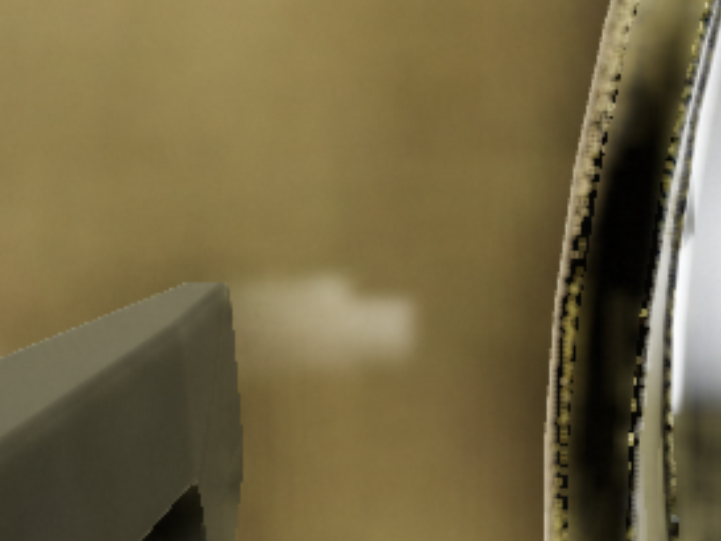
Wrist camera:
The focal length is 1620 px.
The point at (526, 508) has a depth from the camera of 13.4 centimetres.
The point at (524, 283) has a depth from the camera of 13.0 centimetres.
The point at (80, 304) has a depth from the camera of 13.2 centimetres.
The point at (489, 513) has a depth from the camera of 13.5 centimetres.
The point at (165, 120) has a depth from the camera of 12.8 centimetres.
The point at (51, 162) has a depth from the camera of 12.9 centimetres.
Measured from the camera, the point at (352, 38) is 12.5 centimetres away.
